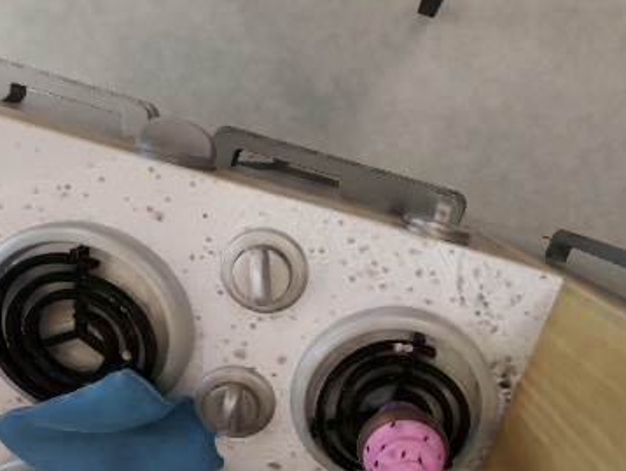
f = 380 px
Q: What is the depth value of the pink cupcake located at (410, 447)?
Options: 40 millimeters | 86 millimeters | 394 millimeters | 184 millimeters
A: 184 millimeters
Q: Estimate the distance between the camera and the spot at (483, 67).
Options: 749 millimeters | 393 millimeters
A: 749 millimeters
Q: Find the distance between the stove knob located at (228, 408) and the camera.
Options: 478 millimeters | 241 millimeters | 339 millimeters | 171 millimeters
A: 241 millimeters
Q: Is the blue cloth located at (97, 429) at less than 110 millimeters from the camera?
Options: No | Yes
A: No
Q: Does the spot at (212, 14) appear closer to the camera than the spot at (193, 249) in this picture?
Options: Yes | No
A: No
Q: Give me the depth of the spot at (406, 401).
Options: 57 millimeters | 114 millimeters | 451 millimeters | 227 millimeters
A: 227 millimeters
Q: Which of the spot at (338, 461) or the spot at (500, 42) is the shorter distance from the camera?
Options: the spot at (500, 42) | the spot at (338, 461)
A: the spot at (338, 461)
